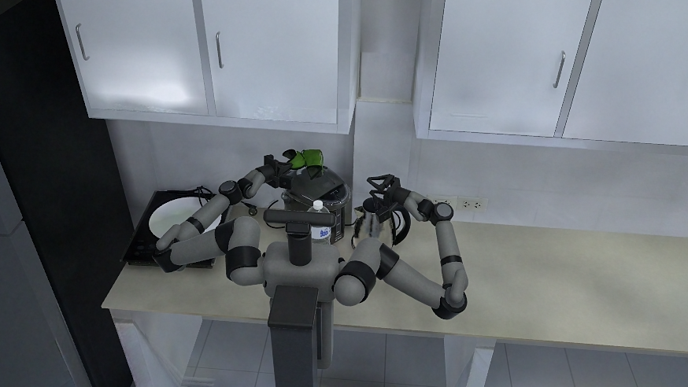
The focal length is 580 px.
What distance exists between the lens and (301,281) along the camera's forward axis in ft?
4.89

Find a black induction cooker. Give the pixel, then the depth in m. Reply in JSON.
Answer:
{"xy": [136, 252], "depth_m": 2.141}

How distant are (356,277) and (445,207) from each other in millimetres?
447

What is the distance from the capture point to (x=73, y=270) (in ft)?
6.72

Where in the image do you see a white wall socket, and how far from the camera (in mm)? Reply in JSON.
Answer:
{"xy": [480, 204], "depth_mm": 2336}

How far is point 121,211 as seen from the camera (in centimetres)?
240.8

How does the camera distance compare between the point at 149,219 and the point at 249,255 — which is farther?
the point at 149,219

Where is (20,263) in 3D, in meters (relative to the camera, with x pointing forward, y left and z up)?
(1.748, 0.972, -0.209)

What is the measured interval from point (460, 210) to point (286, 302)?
1.14 metres

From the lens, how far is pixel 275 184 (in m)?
1.95

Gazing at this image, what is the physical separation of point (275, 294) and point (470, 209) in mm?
1153

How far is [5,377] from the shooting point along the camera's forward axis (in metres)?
2.12

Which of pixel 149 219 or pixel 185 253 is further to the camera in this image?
pixel 149 219

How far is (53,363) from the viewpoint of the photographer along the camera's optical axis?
2.04 meters

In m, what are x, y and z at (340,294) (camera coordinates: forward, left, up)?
(1.438, 0.009, -0.252)

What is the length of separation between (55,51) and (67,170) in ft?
1.28

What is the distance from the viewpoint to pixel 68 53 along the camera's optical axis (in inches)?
76.18

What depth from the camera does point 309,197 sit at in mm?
2070

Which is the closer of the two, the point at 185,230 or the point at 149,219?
the point at 185,230
